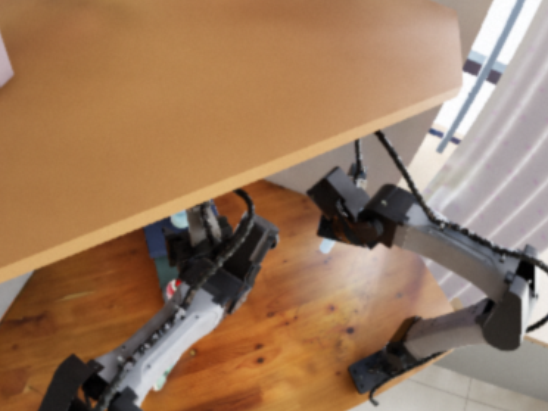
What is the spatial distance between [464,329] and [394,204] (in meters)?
0.231

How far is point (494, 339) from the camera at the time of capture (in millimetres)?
535

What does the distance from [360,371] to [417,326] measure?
0.180m

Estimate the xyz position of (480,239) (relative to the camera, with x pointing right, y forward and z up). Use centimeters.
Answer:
(27.9, 51.9, -4.6)

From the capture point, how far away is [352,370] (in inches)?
32.50

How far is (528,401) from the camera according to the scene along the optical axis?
1.594 m

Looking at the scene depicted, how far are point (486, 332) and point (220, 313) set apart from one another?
1.247 feet

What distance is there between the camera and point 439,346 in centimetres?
66.7

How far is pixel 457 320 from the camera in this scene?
24.43 inches

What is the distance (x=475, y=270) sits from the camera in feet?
1.723

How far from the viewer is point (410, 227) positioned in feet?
1.848

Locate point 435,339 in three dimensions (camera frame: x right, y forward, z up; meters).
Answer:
(0.282, 0.664, -0.226)

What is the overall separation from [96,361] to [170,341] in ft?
0.277

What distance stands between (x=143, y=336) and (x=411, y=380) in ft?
4.928

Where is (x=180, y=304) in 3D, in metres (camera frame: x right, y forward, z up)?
(-0.105, 0.466, -0.114)

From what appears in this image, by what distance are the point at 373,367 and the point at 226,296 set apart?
1.558 ft

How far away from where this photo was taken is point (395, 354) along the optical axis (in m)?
0.738

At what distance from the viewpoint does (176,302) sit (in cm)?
46.7
